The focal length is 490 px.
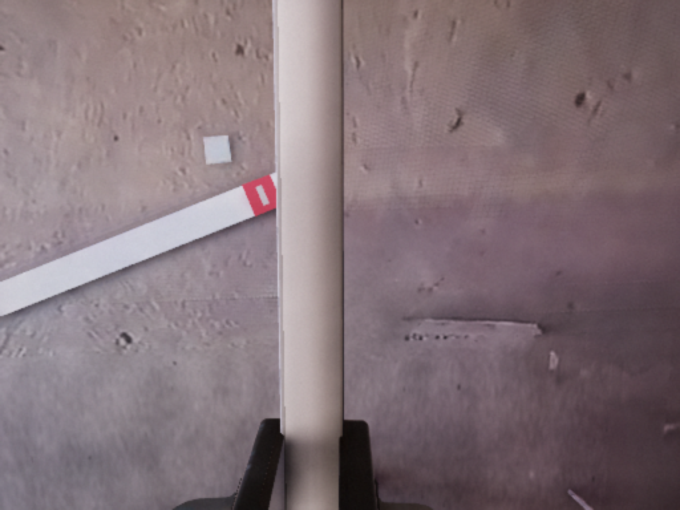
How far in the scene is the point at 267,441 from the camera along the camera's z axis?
0.338 feet

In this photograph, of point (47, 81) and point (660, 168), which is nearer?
point (47, 81)

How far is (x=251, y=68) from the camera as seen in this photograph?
906 mm

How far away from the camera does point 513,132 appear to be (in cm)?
94.7

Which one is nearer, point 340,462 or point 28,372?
point 340,462

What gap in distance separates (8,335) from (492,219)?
3.220ft

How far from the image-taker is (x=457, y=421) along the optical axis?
1028mm

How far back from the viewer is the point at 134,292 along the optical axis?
0.955 m

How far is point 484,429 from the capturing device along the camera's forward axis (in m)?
1.034

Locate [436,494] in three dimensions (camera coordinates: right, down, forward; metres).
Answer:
(0.208, 0.518, 1.050)

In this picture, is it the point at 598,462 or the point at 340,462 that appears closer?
the point at 340,462

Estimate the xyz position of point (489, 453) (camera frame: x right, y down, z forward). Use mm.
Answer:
(320, 426, 1042)

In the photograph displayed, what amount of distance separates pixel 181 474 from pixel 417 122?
0.864 metres

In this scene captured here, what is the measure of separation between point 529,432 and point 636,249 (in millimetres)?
443

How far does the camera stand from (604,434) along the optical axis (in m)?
1.050

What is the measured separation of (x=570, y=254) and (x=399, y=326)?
0.378m

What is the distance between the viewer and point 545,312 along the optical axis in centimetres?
100.3
